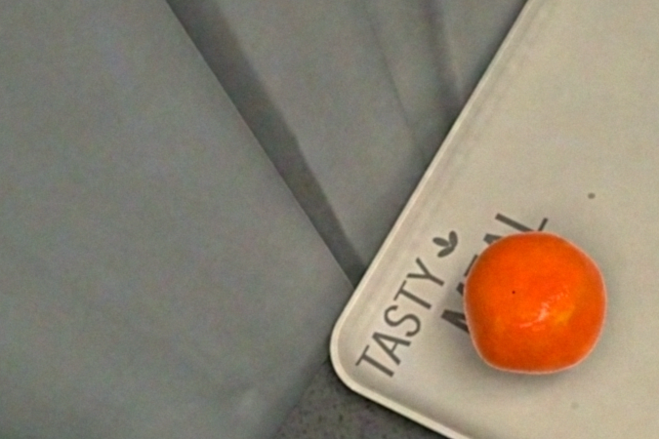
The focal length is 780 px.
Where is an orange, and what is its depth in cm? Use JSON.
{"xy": [525, 299], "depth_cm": 37.8}
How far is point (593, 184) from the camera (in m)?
0.477
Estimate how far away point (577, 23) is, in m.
0.537
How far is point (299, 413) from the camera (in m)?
0.461
